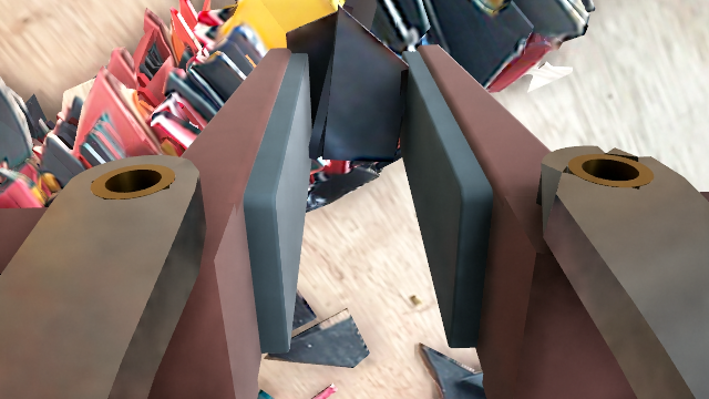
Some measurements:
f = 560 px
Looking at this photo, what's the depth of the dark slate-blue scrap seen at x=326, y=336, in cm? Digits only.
28

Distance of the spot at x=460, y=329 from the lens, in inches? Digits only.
2

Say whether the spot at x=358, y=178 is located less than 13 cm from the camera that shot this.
No.

